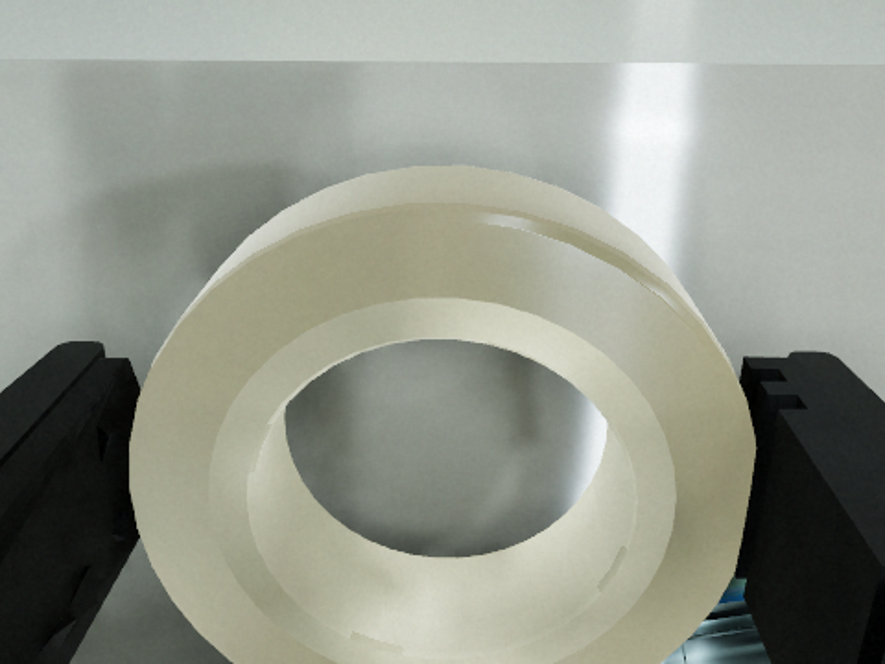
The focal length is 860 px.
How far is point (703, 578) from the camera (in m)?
0.066
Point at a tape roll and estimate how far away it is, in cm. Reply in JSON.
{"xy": [653, 502], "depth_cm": 6.3}
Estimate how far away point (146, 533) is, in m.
0.065
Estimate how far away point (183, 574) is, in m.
0.067
